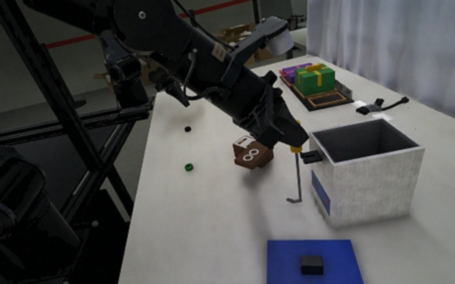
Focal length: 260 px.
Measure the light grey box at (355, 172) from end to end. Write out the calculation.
True size ≈ 15.6 cm
Edge pixels: (310, 182), (421, 160)
Apparent size = √((421 - 310)² + (182 - 160)²) = 113 px
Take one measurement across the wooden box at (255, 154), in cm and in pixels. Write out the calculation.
True size ≈ 8.5 cm
Edge pixels: (232, 147), (270, 159)
Apparent size = √((270 - 232)² + (159 - 147)²) = 40 px
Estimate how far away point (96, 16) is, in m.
0.226
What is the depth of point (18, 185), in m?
0.316
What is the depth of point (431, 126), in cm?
53.9
